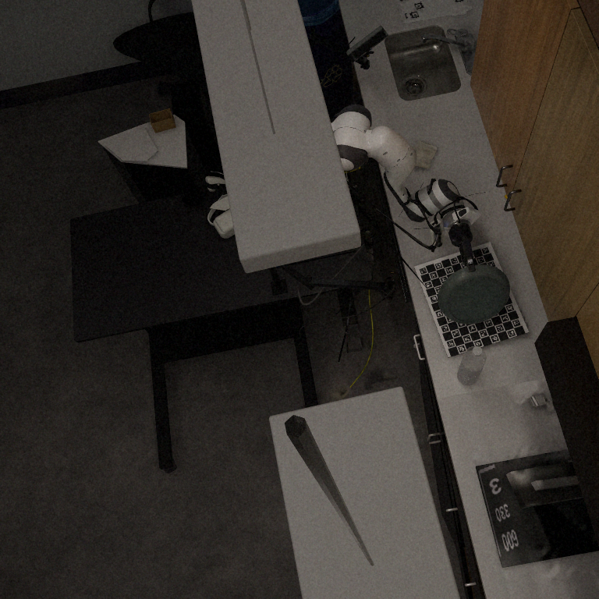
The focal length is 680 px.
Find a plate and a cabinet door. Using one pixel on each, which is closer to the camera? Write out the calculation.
Plate: at (480, 292), depth ≈ 230.5 cm
Cabinet door: at (513, 78), depth ≈ 181.9 cm
Depths: 181.9 < 230.5
Closer: cabinet door
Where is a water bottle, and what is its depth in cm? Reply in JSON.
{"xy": [468, 375], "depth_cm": 225.8}
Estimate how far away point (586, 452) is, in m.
1.593
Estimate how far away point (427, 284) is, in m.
2.536
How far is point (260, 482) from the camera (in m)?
3.188
